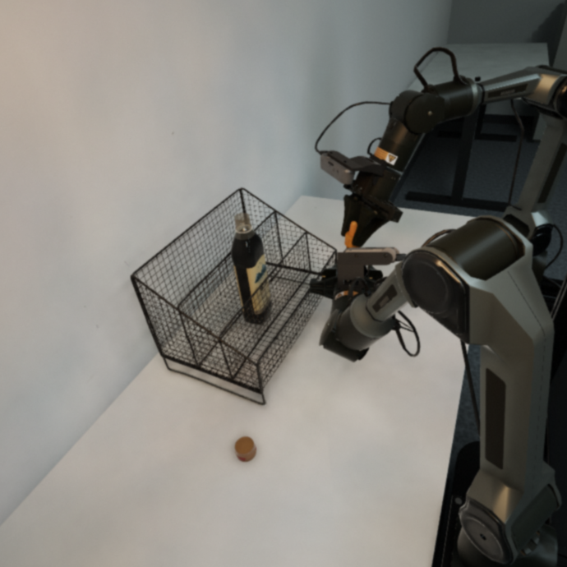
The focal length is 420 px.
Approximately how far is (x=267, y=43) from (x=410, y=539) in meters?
1.070

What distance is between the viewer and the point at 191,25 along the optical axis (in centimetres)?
77.6

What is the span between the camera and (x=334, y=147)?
160.2 cm

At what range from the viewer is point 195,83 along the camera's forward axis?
81.9 cm

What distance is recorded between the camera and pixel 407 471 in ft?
2.086

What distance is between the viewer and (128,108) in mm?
685

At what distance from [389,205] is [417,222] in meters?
0.572

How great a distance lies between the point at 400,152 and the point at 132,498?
680 millimetres

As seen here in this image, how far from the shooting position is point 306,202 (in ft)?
4.470

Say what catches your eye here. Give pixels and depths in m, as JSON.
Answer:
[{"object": "black wire rack", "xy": [205, 371], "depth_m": 0.772}, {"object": "dark vinegar bottle", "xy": [244, 268], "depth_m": 0.776}]

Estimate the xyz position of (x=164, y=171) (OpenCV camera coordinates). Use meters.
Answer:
(-0.225, -0.214, 0.791)

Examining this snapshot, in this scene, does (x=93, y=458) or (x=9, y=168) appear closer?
(x=9, y=168)

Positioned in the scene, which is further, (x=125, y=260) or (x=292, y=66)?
(x=292, y=66)

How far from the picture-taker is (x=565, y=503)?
590 millimetres

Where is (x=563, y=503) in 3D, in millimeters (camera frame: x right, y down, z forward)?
(401, 315, 590)

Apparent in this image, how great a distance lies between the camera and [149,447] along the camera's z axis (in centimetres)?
71.1

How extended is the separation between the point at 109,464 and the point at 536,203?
0.902 m

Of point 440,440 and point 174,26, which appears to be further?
point 174,26
